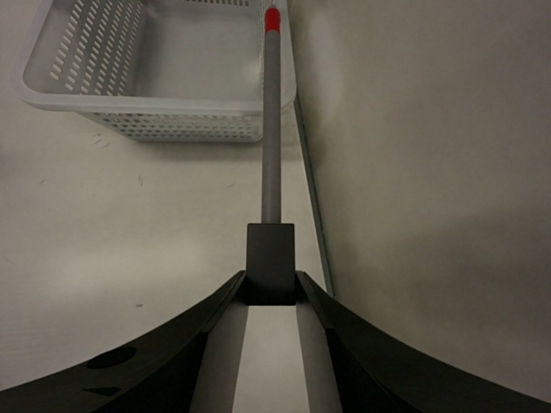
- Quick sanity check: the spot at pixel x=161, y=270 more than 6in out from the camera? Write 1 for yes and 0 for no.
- 1
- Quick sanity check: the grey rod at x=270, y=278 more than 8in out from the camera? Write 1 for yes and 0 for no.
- 0
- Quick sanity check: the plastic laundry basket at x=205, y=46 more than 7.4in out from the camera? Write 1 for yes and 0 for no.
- 1
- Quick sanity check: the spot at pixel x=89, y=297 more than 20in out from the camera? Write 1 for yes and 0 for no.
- 0
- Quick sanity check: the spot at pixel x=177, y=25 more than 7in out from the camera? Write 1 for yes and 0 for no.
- 1
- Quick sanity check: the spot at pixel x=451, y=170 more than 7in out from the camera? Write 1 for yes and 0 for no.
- 0
